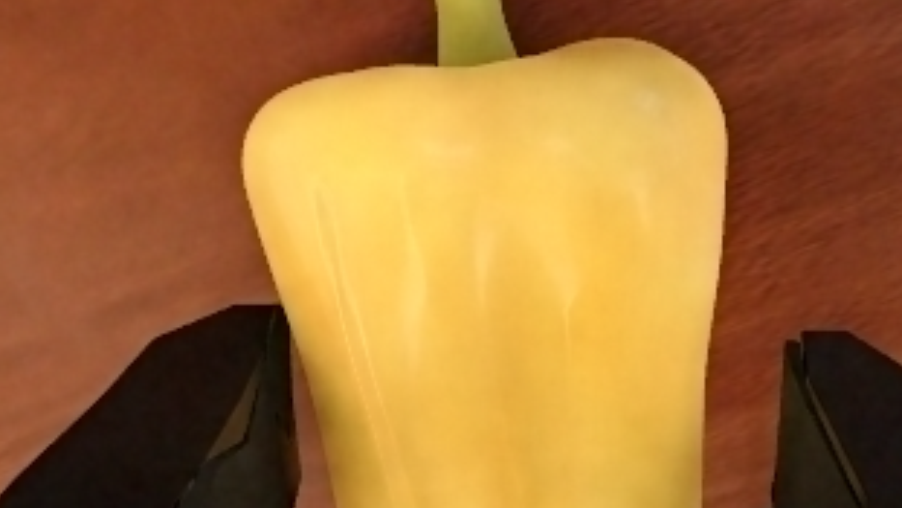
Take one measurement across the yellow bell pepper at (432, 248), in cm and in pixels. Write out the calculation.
Physical span ≈ 4.0 cm
Opposite edges: (261, 237), (718, 269)
Apparent span = sqrt((718 - 261)^2 + (269 - 237)^2) = 458 px
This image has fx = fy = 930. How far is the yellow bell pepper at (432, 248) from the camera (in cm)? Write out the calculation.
Distance = focal length * physical span / apparent span = 930 * 4.0 / 458 = 8.1 cm
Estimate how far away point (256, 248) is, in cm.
11.9
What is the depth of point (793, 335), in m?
0.121
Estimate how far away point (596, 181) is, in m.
0.074
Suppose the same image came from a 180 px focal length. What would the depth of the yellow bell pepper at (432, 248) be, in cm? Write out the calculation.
Distance = focal length * physical span / apparent span = 180 * 4.0 / 458 = 1.6 cm
